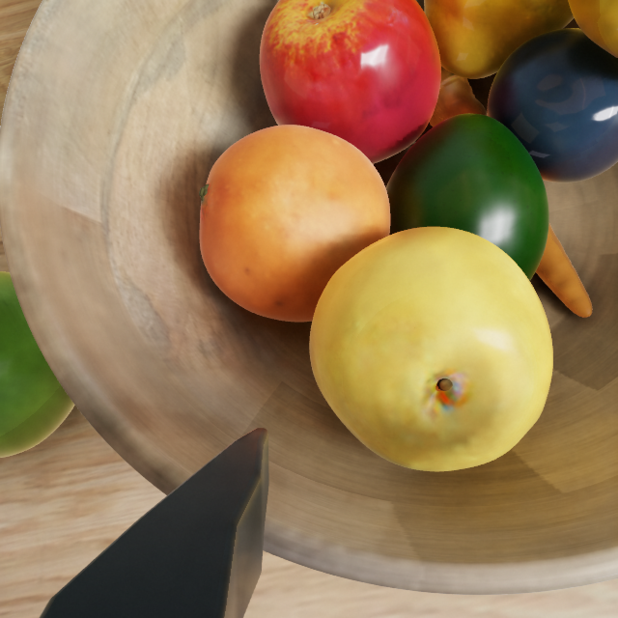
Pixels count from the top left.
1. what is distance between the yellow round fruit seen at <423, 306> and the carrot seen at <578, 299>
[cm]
12.0cm
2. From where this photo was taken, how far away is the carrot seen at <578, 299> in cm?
28.5cm
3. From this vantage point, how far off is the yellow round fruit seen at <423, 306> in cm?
19.4cm
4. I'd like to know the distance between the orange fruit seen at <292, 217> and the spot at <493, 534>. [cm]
11.8cm
